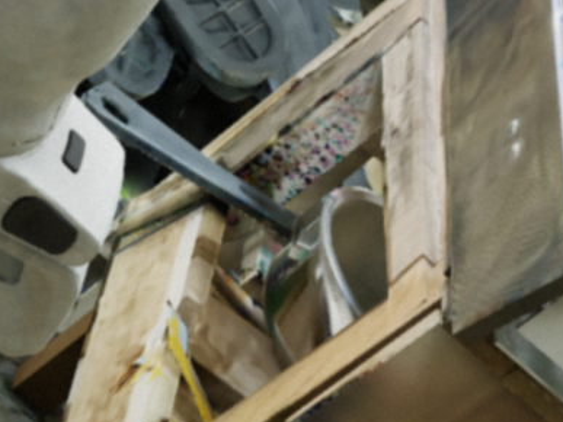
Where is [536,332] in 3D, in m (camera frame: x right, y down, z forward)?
(0.113, 0.054, 1.128)

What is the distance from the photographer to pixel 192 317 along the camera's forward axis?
1.38 meters

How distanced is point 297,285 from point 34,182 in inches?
16.95

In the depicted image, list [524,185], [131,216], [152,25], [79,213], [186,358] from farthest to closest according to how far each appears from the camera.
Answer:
[152,25]
[131,216]
[186,358]
[524,185]
[79,213]

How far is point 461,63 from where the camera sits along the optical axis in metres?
1.30

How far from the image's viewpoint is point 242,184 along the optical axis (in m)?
1.44

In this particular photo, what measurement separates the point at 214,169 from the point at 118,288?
8.7 cm

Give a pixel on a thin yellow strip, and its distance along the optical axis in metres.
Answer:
(184,358), 1.345 metres

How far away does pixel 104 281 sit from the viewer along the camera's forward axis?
145.0 centimetres

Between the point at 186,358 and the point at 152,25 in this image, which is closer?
the point at 186,358

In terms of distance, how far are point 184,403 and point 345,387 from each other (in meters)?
0.20

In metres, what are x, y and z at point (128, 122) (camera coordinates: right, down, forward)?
(-0.086, -0.050, 1.433)

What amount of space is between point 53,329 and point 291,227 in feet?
1.19

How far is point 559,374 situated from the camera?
45.96 inches

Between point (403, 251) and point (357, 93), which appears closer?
point (403, 251)

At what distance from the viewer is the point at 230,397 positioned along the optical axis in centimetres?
139.2

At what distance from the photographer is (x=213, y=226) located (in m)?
1.42

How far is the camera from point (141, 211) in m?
1.48
